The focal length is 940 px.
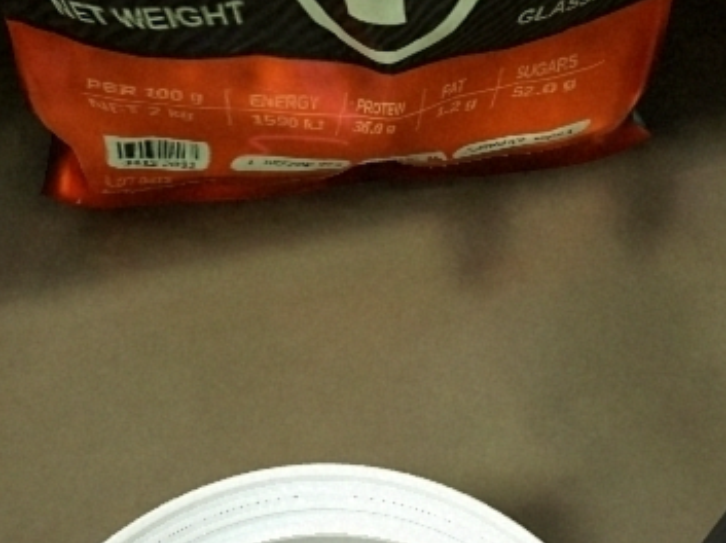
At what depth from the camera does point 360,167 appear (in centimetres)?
43.0

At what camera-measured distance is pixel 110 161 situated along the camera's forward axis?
0.40m

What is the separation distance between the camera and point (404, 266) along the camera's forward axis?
0.40m

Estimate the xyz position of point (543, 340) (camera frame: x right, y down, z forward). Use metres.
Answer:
(0.073, 0.027, 0.377)

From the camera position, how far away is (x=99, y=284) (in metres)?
0.40

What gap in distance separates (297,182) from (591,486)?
182 mm

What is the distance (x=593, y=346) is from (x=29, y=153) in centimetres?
27.6

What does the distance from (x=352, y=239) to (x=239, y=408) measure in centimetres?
9.5

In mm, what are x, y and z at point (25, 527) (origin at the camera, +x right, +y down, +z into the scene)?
(-117, 88, 329)

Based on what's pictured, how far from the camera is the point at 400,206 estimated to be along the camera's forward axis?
424mm

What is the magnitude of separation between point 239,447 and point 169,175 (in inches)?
4.93

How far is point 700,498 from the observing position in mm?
333

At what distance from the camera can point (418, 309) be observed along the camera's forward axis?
38.7cm

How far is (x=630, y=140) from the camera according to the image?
44.5 centimetres

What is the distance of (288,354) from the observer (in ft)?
1.22

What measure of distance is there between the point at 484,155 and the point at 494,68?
2.01 inches

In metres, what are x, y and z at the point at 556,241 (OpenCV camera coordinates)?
(0.085, -0.013, 0.410)

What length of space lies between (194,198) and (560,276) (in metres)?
0.17
